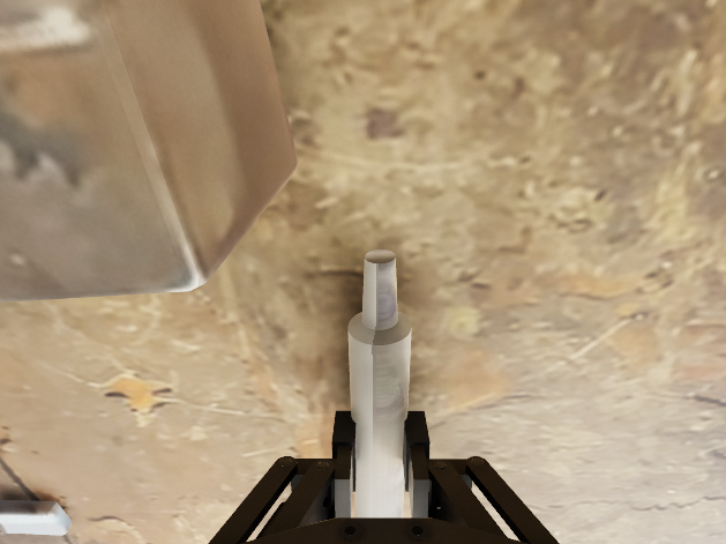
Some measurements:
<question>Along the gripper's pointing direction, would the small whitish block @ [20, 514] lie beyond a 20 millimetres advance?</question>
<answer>yes</answer>
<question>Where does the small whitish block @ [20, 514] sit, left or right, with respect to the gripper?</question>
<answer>left</answer>
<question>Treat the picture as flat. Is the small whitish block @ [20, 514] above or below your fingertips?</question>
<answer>below</answer>
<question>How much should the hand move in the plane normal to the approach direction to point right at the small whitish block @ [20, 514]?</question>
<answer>155 millimetres to the left, then 64 millimetres down</answer>
